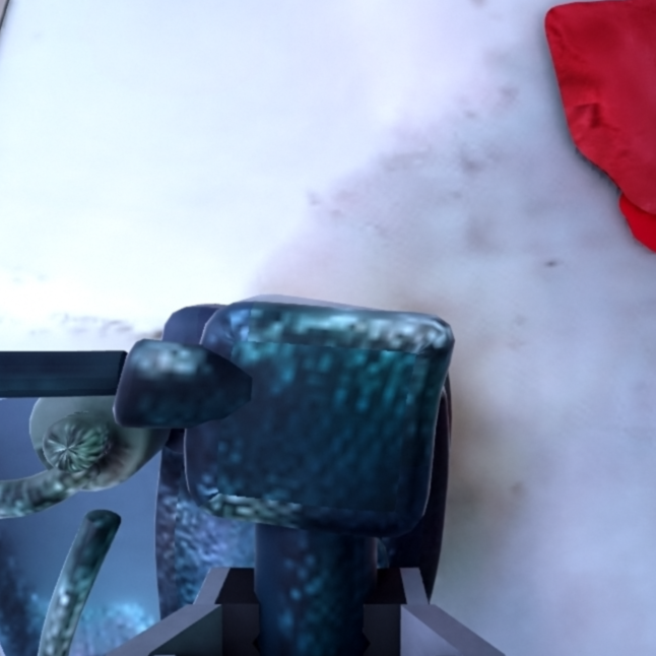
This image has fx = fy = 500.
Query: please estimate depth for the spot at pixel (305, 116)
Result: 11.1 in.
Query: What depth would a depth sensor at the camera report for the spot at pixel (574, 181)?
Result: 10.9 in.
Query: The spot at pixel (62, 259) and the spot at pixel (305, 116): distance?
Result: 6.3 in.
